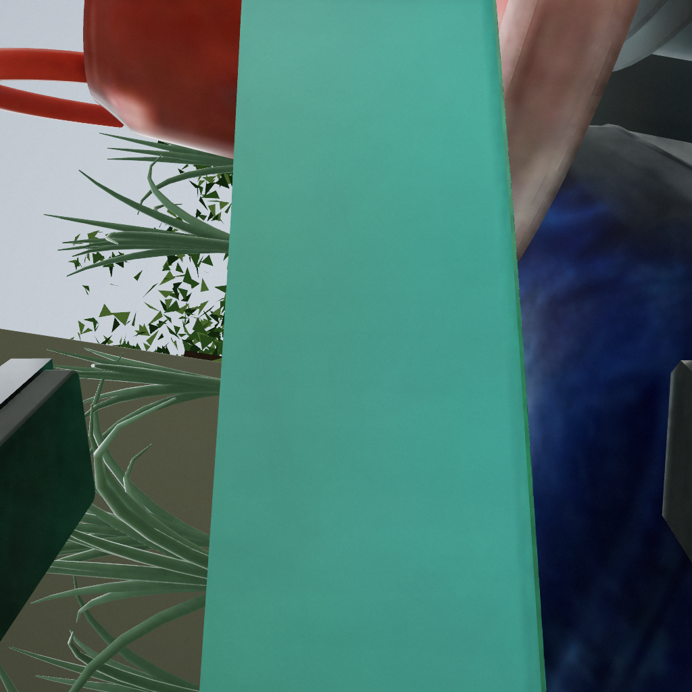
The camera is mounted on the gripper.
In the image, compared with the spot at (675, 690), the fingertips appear higher.
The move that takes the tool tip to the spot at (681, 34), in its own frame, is 5 in right, 2 in up and 10 in forward.
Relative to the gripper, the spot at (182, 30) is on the left.
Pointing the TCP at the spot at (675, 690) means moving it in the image down.
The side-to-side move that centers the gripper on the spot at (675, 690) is 3 in right.
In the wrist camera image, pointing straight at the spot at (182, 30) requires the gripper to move up.
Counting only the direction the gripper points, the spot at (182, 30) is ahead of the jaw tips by 17 in.
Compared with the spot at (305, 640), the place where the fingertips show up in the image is higher.
